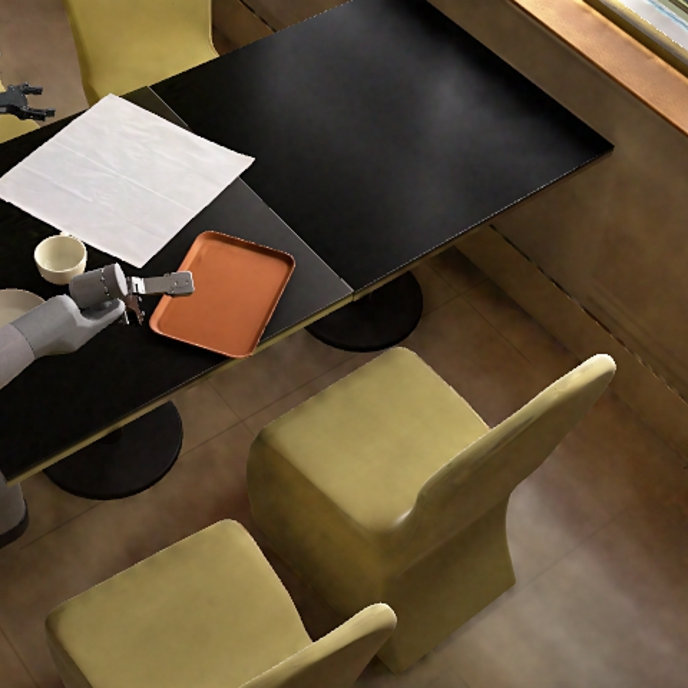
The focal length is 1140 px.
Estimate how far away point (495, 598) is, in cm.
272.9
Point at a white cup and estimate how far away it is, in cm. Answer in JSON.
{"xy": [53, 251], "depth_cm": 234.3}
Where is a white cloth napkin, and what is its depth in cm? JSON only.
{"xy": [113, 175], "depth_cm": 254.1}
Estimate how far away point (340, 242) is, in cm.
247.1
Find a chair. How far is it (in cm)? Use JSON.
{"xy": [387, 459], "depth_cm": 245.8}
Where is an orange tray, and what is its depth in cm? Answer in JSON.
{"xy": [204, 318], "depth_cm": 230.1}
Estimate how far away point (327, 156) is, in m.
2.637
